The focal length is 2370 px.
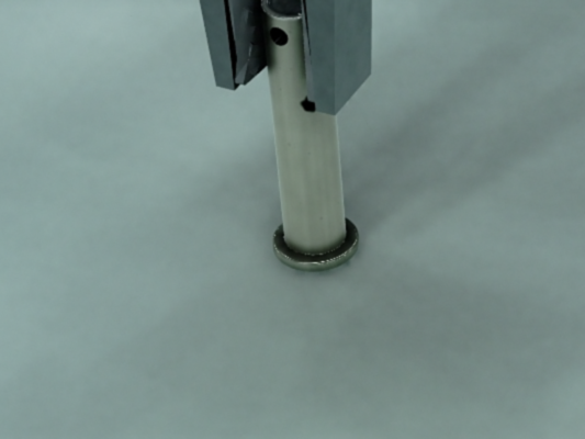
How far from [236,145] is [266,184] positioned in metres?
0.017

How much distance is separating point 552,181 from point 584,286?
0.038m

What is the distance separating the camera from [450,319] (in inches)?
19.41

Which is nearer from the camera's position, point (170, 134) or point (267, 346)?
point (267, 346)

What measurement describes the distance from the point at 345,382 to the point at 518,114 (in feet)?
0.325

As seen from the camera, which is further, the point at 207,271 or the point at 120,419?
the point at 207,271

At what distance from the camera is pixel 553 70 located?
562 millimetres

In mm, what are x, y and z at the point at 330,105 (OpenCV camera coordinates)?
(8, -23, 474)

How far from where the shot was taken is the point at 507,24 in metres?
0.579

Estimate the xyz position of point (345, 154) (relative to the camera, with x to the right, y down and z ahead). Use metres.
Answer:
(0.012, -0.015, 0.542)

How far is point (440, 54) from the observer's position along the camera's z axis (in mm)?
571

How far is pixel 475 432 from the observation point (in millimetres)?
465

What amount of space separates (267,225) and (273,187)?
14 millimetres

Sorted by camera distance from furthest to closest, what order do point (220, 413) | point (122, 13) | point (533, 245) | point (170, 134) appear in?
point (122, 13) > point (170, 134) > point (533, 245) > point (220, 413)

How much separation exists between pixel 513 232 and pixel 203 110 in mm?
88

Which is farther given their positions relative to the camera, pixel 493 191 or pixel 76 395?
pixel 493 191

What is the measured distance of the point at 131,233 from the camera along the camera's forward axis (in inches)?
20.66

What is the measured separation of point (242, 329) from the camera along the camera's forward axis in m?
0.496

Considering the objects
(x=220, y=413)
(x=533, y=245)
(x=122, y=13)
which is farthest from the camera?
(x=122, y=13)

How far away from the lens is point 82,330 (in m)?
0.499

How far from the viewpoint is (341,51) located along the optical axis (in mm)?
468

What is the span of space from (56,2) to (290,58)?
0.462 ft

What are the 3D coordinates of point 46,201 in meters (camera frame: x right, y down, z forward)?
(-0.056, -0.004, 0.537)
